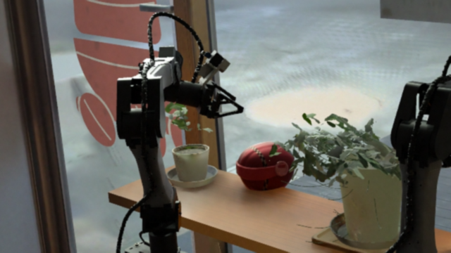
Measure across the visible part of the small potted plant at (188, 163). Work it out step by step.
Real span ≈ 9.1 cm
Endpoints: (174, 163), (207, 163)
Apparent span = 207 - 174 = 33 px
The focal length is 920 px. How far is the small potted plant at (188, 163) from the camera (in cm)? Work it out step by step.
Distance = focal length * real span / apparent span = 920 * 9.1 / 33 = 253.7 cm
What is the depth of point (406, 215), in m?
1.622
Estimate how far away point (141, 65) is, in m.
2.092
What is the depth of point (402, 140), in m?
1.595
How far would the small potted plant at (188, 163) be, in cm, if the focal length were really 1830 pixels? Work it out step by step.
Distance = focal length * real span / apparent span = 1830 * 9.1 / 33 = 504.6 cm
